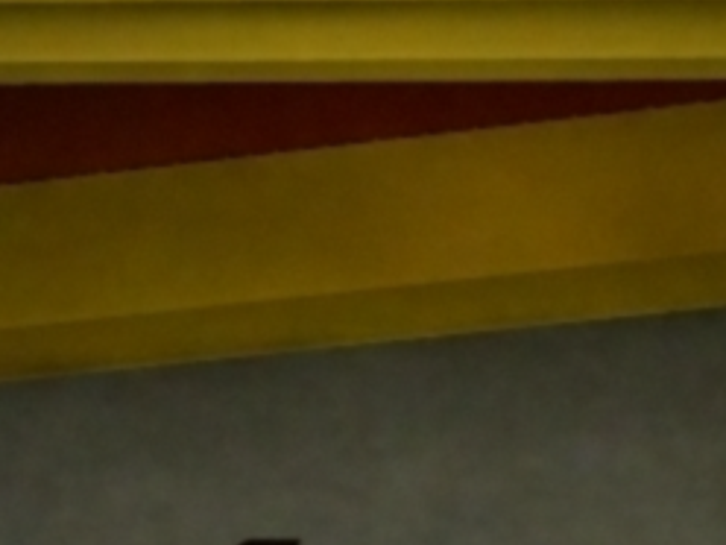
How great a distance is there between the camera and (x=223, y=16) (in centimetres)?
15.1

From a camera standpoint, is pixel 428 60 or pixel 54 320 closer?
pixel 428 60

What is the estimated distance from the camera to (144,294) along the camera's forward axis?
210mm

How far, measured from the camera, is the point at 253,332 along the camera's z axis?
8.28 inches

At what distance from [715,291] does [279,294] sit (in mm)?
68

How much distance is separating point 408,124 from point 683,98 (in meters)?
0.041

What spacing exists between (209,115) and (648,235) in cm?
6.9

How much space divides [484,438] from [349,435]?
0.087ft

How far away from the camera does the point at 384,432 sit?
0.257 m

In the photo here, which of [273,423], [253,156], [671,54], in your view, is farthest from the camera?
[273,423]

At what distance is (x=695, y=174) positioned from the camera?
0.632ft

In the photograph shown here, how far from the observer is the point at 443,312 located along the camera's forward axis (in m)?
0.205

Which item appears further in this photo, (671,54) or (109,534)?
(109,534)

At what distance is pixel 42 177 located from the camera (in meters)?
0.207

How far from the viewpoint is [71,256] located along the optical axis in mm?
210

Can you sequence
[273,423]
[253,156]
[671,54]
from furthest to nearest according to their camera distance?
[273,423] → [253,156] → [671,54]

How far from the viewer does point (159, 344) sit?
0.213 metres

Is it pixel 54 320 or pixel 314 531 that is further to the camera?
pixel 314 531

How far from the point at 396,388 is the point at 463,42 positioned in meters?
0.117

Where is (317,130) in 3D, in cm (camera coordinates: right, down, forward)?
(-0.7, -2.1, 19.9)

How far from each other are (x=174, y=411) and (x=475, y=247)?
8.8cm

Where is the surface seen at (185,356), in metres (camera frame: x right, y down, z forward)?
(-0.028, 0.014, 0.215)

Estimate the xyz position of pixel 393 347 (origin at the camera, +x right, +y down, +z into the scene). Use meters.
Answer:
(0.006, 0.014, 0.252)
